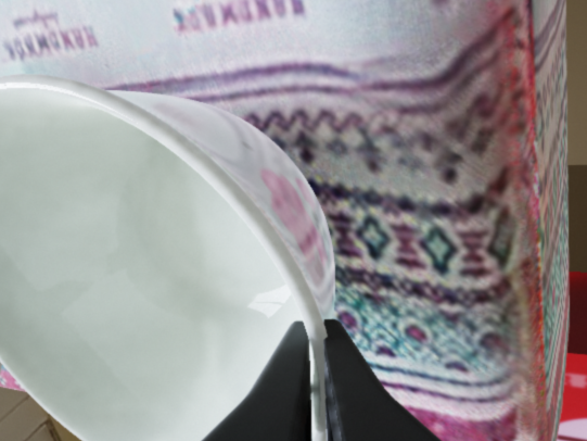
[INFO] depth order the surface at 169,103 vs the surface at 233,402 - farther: surface at 233,402
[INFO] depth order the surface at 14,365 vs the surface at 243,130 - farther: surface at 14,365
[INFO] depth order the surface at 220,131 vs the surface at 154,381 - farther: surface at 154,381
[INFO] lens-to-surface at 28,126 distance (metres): 0.131
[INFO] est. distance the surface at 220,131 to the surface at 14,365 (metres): 0.096
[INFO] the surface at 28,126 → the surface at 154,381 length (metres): 0.079
